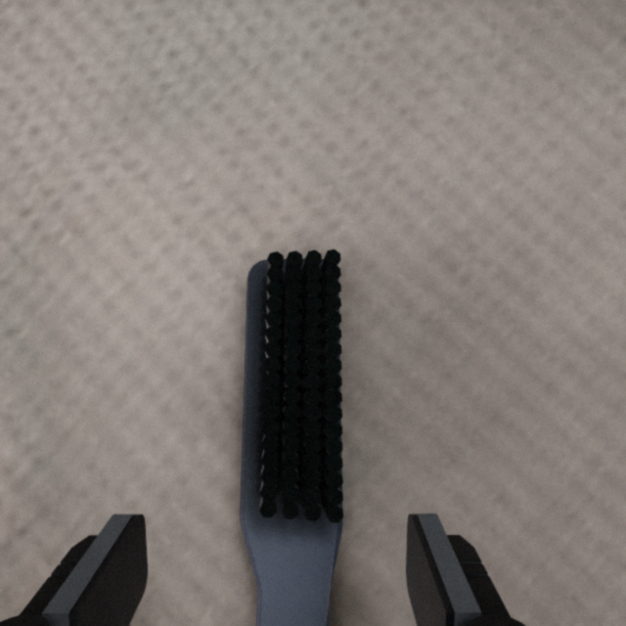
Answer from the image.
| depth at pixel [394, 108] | 8.6 in |
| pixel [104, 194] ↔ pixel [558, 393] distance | 7.9 in |
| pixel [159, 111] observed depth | 8.6 in |
